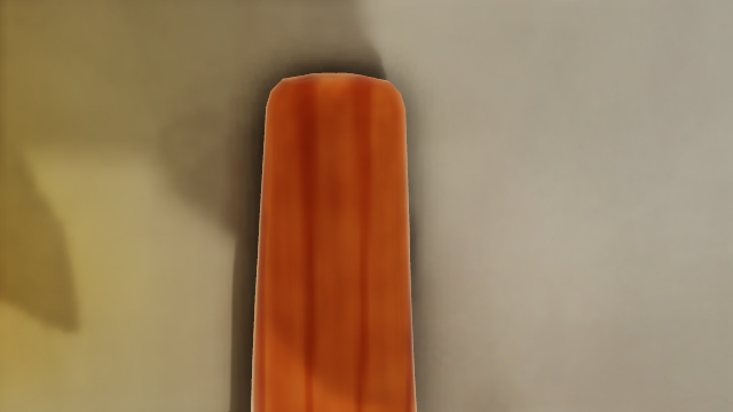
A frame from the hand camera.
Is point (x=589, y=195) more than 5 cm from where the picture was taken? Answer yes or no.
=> Yes
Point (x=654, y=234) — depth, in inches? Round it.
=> 5 in
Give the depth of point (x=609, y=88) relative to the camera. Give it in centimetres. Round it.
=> 11 cm
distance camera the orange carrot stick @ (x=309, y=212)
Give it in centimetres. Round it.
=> 10 cm
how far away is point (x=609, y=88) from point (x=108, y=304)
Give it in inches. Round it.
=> 3 in
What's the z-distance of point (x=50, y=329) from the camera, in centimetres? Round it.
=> 12 cm
